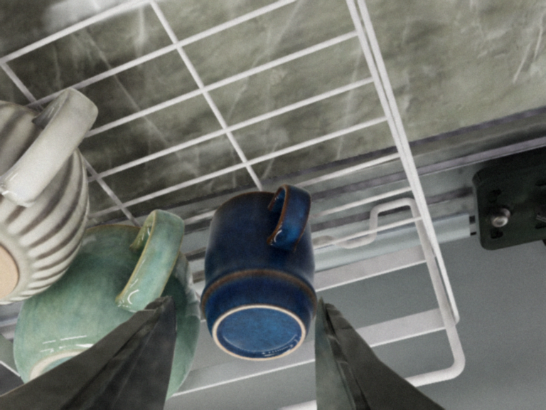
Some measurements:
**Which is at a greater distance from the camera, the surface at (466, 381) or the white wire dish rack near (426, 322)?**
the surface at (466, 381)

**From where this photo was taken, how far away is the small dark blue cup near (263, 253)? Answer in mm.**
281 millimetres

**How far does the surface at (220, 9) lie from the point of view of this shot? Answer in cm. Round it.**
29 centimetres

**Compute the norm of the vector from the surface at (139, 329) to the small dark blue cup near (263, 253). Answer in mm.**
169 millimetres

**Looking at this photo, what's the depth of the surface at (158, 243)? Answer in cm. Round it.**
28 centimetres

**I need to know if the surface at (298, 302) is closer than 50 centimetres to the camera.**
yes

